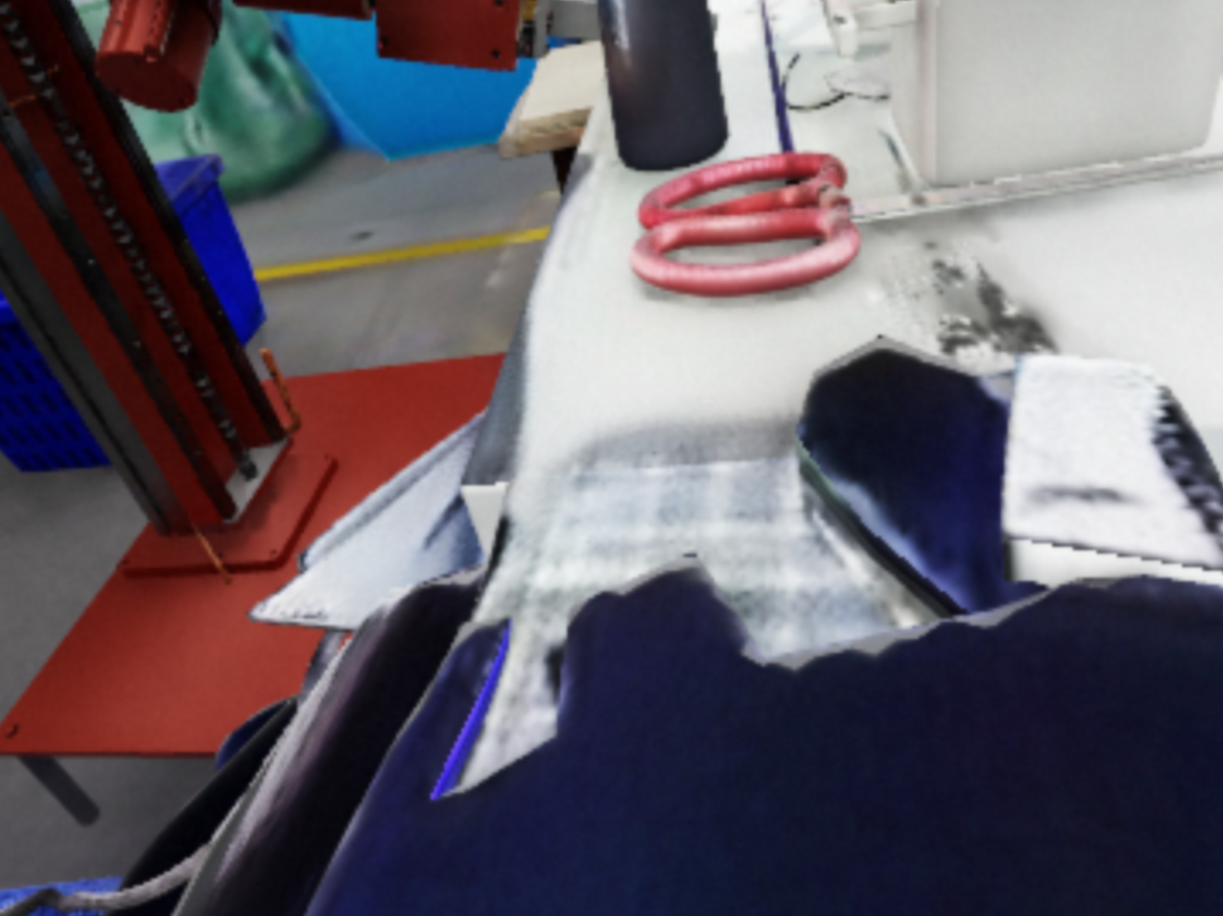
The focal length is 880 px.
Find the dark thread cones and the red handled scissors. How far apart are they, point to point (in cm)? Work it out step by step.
Dark thread cones: pixel (657, 1), depth ≈ 36.5 cm
Red handled scissors: pixel (787, 210), depth ≈ 31.9 cm
Difference in the image plane ≈ 10.4 cm
Depth difference = 36.5 - 31.9 = 4.6 cm
Total distance = √(difference in the image plane² + depth difference²) = √(10.4² + 4.6²) = 11.4 cm
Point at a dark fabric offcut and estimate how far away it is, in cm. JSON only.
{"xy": [900, 428], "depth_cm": 20.5}
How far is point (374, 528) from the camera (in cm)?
30.2
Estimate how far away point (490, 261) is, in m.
2.041
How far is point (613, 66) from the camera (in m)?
0.390
